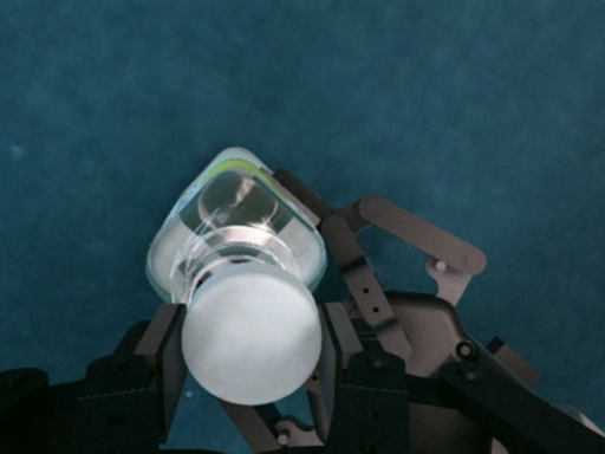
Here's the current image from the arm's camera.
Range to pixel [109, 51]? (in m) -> 0.323m
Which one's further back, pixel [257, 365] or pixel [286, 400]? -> Pixel [286, 400]
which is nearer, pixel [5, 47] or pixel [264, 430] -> Pixel [264, 430]
